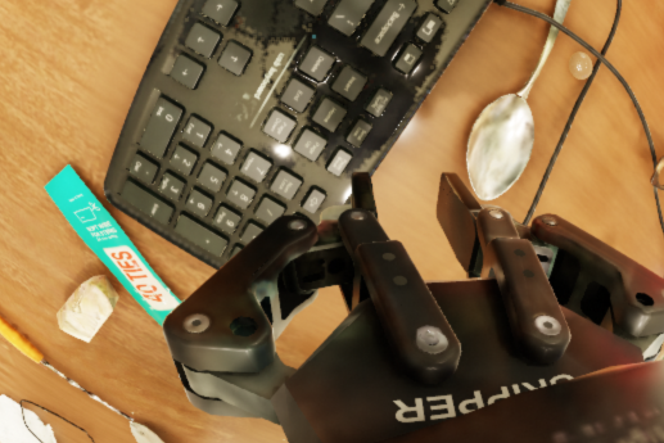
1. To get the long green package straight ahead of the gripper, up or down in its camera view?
down
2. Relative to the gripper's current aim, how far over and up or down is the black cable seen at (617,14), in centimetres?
right: 15.5 cm; up: 9.2 cm
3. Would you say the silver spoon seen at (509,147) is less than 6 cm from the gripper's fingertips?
nope
